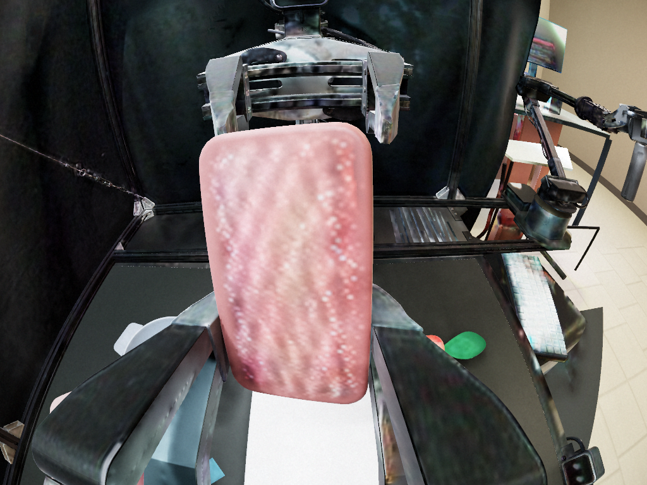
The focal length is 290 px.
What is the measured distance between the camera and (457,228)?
57.0 cm

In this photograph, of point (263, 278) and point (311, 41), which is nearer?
point (263, 278)

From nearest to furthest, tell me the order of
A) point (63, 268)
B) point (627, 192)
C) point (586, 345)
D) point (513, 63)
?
point (627, 192) → point (63, 268) → point (513, 63) → point (586, 345)

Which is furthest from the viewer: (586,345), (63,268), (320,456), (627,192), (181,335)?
(586,345)

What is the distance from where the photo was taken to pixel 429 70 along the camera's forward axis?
0.458 meters

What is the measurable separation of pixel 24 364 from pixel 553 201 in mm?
994

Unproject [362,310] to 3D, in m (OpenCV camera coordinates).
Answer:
(0.009, 0.016, 0.068)

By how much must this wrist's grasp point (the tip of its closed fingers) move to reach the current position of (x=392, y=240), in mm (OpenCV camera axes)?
(141, -19, 443)

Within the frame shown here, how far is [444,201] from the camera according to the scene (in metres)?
0.624

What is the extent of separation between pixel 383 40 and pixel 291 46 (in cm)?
38.3

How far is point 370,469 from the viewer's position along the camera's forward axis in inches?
9.30

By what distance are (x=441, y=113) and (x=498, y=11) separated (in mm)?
264

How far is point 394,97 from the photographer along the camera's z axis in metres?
0.115

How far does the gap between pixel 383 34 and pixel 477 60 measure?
18.4 centimetres

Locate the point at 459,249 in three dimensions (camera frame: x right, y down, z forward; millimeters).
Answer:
(250, 13, 496)

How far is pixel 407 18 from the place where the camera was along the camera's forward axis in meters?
0.401

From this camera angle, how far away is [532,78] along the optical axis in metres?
0.471

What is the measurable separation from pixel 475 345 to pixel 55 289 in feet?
2.175

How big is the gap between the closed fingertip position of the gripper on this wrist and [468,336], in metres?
0.335

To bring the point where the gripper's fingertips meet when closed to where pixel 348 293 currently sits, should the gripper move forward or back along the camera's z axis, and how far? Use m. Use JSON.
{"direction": "back", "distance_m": 0.032}

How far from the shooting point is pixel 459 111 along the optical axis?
0.509 m

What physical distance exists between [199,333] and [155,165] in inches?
25.57

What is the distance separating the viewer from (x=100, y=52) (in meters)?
0.372

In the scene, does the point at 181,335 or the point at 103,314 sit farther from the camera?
the point at 103,314

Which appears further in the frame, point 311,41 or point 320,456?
point 320,456

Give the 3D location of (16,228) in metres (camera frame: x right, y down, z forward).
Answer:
(-0.463, -0.021, 0.263)

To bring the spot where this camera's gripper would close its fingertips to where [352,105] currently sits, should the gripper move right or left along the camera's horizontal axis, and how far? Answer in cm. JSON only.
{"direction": "right", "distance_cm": 3.0}
